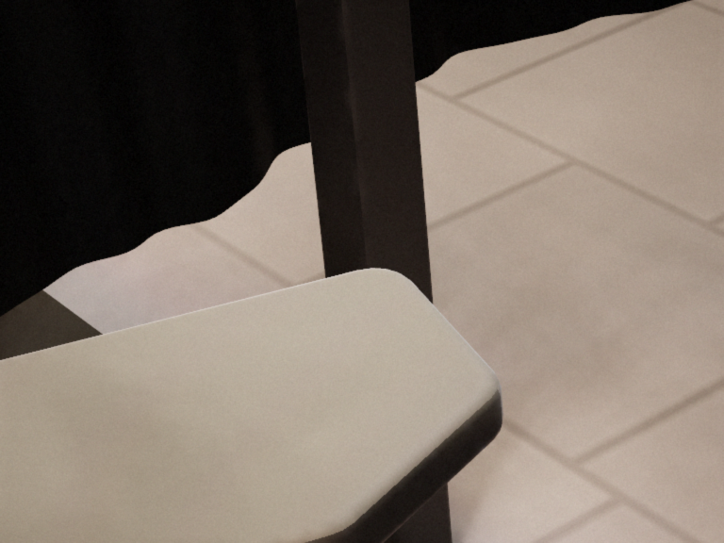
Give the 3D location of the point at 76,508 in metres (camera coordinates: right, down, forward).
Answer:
(-0.064, 0.053, 0.504)

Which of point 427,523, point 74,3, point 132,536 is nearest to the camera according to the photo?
point 132,536

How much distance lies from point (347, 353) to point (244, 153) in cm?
91.7

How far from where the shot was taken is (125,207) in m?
1.405

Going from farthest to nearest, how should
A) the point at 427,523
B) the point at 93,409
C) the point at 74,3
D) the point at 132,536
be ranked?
the point at 427,523, the point at 74,3, the point at 93,409, the point at 132,536

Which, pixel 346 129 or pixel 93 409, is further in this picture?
pixel 346 129

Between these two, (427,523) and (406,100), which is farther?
(427,523)

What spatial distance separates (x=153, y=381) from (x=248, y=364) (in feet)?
0.077

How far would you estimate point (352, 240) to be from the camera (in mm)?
1391

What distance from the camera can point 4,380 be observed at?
1.814ft

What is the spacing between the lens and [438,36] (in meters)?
1.600

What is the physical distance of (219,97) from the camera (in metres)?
1.421

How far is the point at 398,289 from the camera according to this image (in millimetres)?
574

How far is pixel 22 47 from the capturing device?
1.322 meters

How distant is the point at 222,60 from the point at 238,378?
2.909ft

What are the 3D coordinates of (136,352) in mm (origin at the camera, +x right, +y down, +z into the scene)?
(-56, 20, 559)

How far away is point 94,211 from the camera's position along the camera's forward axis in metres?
1.394

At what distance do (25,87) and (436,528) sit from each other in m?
0.420

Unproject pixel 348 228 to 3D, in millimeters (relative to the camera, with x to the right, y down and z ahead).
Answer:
(-8, -27, 1389)

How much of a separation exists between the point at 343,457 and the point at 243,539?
35 millimetres

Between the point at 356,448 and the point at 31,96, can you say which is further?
the point at 31,96

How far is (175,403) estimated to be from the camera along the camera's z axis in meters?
0.537

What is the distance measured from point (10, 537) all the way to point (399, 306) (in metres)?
0.122
